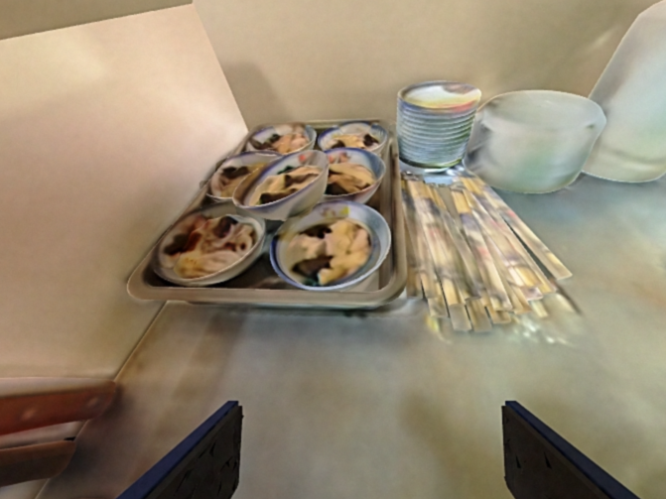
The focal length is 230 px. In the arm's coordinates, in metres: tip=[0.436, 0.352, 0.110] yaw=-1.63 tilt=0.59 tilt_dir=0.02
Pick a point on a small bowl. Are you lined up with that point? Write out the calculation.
Small bowl: at (296, 175)
Going straight down, the gripper lands at: (377, 441)
Error right in the image ≈ -0.092 m
Error up in the image ≈ 0.263 m
Image right, in the arm's axes = (cos(yaw), sin(yaw)) = (cos(-1.63), sin(-1.63)) = (-0.059, -0.998)
Image up, in the arm's axes = (-sin(yaw), cos(yaw)) = (0.998, -0.059)
Move = error right * image right + error up * image up = -0.092 * (-0.059, -0.998) + 0.263 * (0.998, -0.059) = (0.268, 0.076) m
Goal = tip + move = (0.436, 0.352) + (0.268, 0.076) = (0.704, 0.428) m
Distance to move = sqrt(0.268^2 + 0.076^2) = 0.279 m
Lined up (within 0.02 m)? 0.279 >= 0.02, so no
